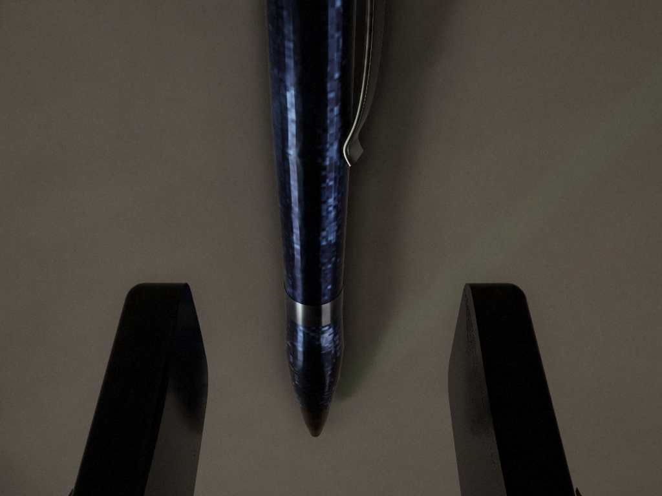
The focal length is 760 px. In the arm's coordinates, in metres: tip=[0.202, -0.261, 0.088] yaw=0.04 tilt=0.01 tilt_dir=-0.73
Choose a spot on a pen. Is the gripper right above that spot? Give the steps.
Pen: at (320, 68)
Where the gripper would land: (324, 197)
Error right in the picture ≈ 0.000 m
Error up in the picture ≈ 0.022 m
Picture right, in the arm's axes = (cos(yaw), sin(yaw)) = (cos(0.04), sin(0.04)) = (0.999, 0.040)
Picture up, in the arm's axes = (-sin(yaw), cos(yaw)) = (-0.040, 0.999)
Move = error right × picture right + error up × picture up = 0.000 × (0.999, 0.040) + 0.022 × (-0.040, 0.999) = (-0.001, 0.022) m
Target = tip + move = (0.202, -0.261) + (-0.001, 0.022) = (0.201, -0.239) m
Length of the move = √((-0.001)² + 0.022²) = 0.022 m
Lined up (within 0.02 m)? 0.022 ≥ 0.02, so no
